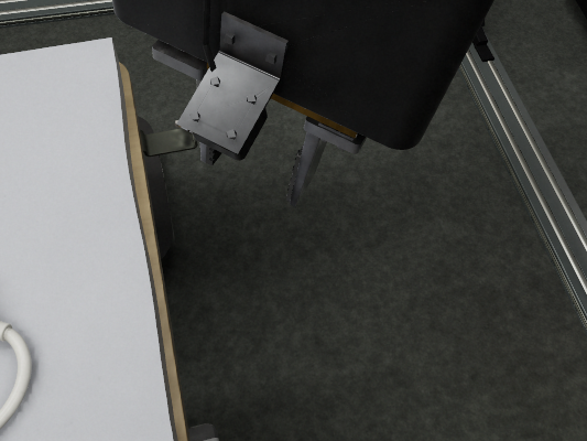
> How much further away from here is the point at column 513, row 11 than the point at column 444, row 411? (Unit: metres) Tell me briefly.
0.50 m behind.
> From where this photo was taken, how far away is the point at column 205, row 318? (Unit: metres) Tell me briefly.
Roughly 1.03 m.
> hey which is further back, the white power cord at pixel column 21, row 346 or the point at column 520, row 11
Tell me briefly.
I think the point at column 520, row 11.
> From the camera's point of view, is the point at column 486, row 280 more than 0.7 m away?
Yep
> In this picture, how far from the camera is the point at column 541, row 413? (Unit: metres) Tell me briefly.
Roughly 0.96 m.
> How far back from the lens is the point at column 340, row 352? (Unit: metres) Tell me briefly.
The point at column 340, row 352 sits about 1.01 m away.
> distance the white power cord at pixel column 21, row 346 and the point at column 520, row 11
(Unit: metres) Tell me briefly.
Roughly 1.46 m in a straight line.
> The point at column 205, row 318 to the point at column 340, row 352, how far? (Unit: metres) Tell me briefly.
Around 0.24 m, point to point.
